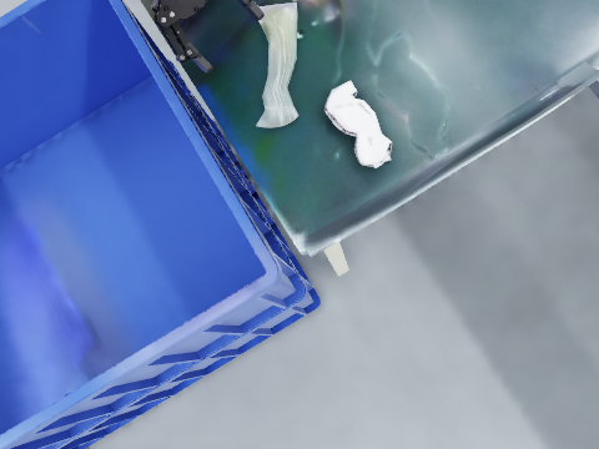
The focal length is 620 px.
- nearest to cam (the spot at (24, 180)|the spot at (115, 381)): the spot at (115, 381)
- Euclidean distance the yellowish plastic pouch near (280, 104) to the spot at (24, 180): 709 millimeters
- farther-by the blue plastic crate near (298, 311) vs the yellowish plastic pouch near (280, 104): 535 millimeters
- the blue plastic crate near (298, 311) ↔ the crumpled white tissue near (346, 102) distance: 645 millimeters
